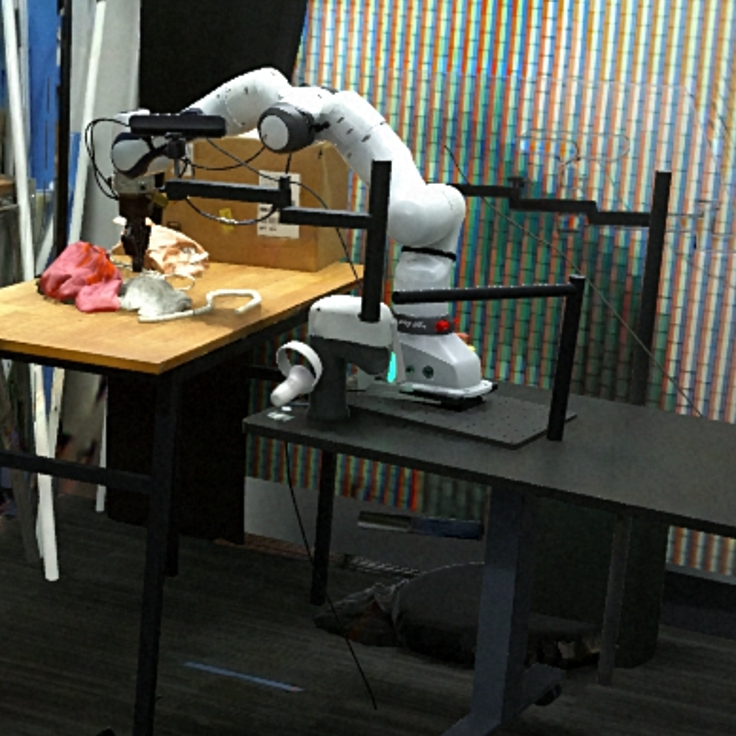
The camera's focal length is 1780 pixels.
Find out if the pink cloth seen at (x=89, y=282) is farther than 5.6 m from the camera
no

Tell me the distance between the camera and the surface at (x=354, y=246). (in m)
4.65 m

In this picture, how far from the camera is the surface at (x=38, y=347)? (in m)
3.36 m

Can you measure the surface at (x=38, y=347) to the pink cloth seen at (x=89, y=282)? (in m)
0.40 m

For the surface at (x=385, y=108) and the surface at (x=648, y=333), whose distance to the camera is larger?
the surface at (x=385, y=108)

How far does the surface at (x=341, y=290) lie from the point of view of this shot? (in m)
4.11 m

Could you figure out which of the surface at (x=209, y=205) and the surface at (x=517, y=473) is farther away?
the surface at (x=209, y=205)

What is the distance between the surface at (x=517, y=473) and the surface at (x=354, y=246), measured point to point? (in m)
1.60 m

